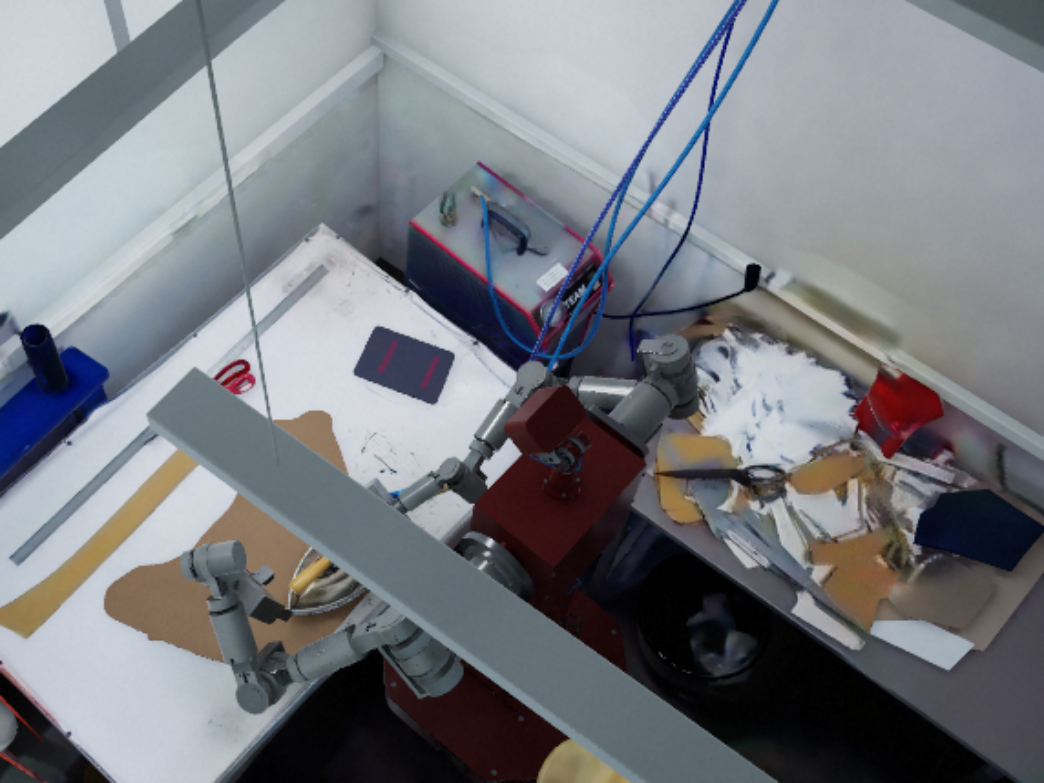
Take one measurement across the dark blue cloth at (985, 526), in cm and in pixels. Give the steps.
Real size ≈ 25.0 cm
Edge pixels: (925, 509), (1036, 541)
Size in the image = sqrt((1036 - 925)^2 + (541 - 509)^2) = 116 px
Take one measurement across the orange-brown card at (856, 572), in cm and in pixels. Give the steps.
Real size ≈ 20.6 cm
Edge pixels: (851, 540), (866, 629)
Size in the image = sqrt((866 - 851)^2 + (629 - 540)^2) = 90 px
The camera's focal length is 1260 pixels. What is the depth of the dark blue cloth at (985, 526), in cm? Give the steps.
Depth = focal length * real size / size in the image = 1260 * 25.0 / 116 = 271.6 cm
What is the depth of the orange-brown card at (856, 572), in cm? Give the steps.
Depth = focal length * real size / size in the image = 1260 * 20.6 / 90 = 288.4 cm
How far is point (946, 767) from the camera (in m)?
3.23
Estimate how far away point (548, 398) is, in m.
2.01
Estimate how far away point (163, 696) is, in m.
2.50
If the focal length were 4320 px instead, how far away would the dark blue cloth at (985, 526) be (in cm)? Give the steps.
Depth = focal length * real size / size in the image = 4320 * 25.0 / 116 = 931.0 cm
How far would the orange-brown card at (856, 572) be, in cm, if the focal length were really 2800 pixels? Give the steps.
Depth = focal length * real size / size in the image = 2800 * 20.6 / 90 = 640.9 cm
